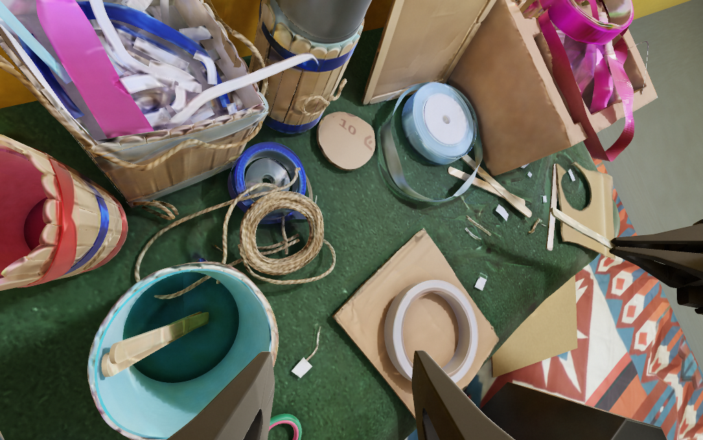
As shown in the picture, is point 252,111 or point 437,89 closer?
point 252,111

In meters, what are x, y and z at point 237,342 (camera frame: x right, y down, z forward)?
(-0.083, 0.089, 0.254)

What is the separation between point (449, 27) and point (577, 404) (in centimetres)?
59.0

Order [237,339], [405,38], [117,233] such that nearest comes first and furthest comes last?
[117,233], [237,339], [405,38]

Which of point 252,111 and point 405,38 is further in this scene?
point 405,38

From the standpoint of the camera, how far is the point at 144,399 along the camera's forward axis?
0.617 feet

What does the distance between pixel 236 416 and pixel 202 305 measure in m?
0.212

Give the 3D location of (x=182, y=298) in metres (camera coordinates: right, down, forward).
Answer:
(-0.125, 0.058, 0.259)

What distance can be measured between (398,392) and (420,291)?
0.093 m

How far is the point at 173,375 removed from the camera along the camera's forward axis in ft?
0.816

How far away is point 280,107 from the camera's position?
0.282 m

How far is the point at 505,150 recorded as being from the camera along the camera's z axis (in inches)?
15.49

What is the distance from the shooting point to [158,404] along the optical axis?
0.189 m

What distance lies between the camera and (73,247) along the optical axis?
0.167 metres

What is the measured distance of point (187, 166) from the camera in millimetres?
233

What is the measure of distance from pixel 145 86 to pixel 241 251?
0.420ft

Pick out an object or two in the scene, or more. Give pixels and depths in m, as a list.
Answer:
- wooden craft stick [565,220]: 0.348 m
- wooden stick box [141,148]: 0.173 m
- brown twine coil [313,211]: 0.285 m
- pink ribbon [547,28]: 0.345 m
- light blue ribbon spool [445,122]: 0.389 m

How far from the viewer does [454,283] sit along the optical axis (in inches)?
14.48
